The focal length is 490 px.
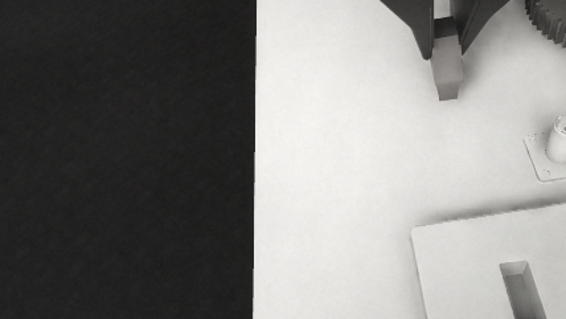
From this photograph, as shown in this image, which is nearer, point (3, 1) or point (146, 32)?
point (146, 32)

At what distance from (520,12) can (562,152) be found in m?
0.074

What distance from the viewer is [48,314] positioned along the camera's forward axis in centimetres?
17.6

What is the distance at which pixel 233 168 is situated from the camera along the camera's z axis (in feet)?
0.625

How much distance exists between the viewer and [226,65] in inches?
8.83

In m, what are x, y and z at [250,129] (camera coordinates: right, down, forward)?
(-0.013, -0.012, 0.199)

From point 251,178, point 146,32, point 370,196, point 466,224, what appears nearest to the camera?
point 466,224

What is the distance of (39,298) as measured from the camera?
0.181 meters

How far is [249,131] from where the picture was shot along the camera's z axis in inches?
7.83

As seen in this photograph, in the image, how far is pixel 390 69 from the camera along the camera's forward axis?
0.190 m

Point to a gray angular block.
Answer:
(443,62)

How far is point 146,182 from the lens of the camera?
19.8cm

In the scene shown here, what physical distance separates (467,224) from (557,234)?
2.4 cm

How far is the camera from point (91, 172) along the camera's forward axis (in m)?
0.208

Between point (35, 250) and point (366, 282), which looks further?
point (35, 250)

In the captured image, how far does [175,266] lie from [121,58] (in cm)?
12.0

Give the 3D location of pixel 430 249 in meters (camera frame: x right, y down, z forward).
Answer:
(0.042, 0.026, 0.138)

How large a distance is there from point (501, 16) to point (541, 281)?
113mm
